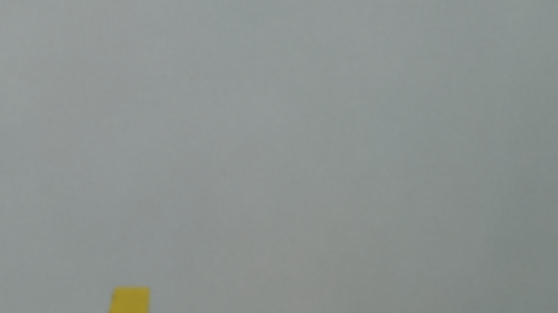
- Check whether the distance from the camera to point <525, 83> exceeds 100 centimeters.
A) No B) Yes
- A
- From this vantage point, how far off is point <364, 258>?
A) 37.3 centimeters B) 69.5 centimeters
- B
- Estimate the distance from the camera to point <297, 71>.
A) 69.2 centimeters B) 38.4 centimeters
- A
- Does point <451, 1> fall at a range of less than 30 centimeters from the camera?
A) Yes B) No
- B
- How far does point <90, 36> lie from the point of view of this shot?
A) 64.9 centimeters B) 102.1 centimeters
- A
- What's the depth to point <332, 218>?
A) 121.3 centimeters B) 69.1 centimeters
- B
